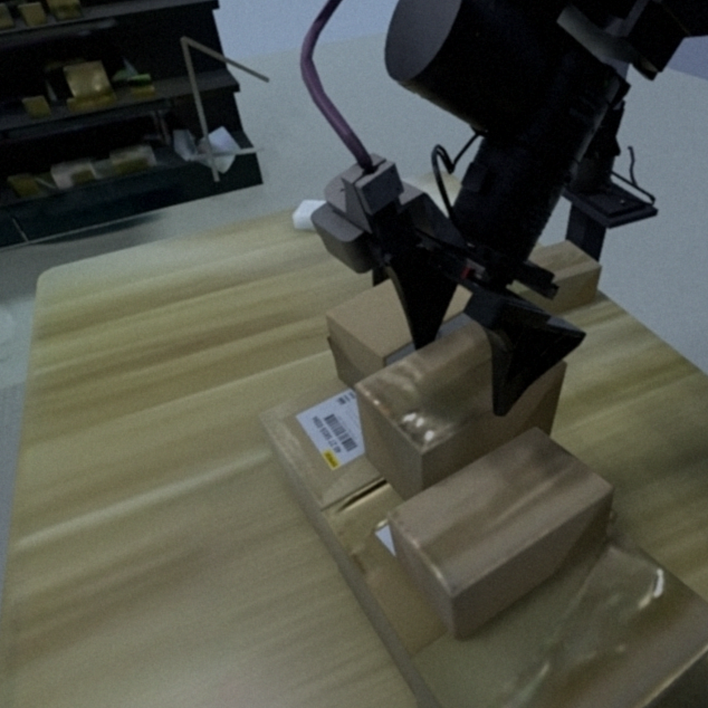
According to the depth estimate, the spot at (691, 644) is 29.5 centimetres from the camera.
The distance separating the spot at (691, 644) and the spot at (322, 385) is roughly 36.4 centimetres.
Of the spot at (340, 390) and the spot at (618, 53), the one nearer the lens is the spot at (618, 53).
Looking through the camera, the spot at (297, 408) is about 51.4 centimetres away.
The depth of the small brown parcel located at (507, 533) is 32.1 centimetres.
